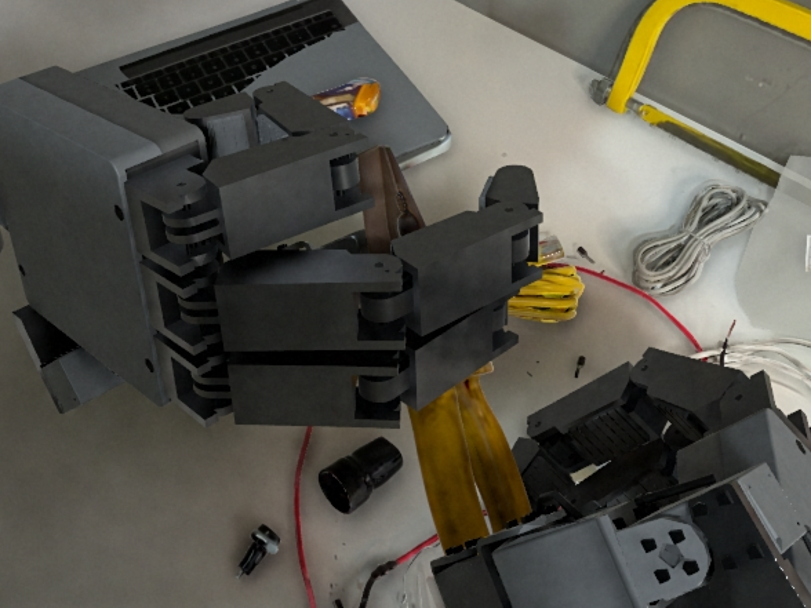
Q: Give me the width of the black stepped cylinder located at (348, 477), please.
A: About 0.023 meters.
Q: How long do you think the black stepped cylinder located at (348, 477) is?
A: About 0.049 meters.
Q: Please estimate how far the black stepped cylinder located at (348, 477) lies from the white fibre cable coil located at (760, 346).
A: About 0.271 meters.
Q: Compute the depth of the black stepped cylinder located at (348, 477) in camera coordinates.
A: About 0.602 meters.
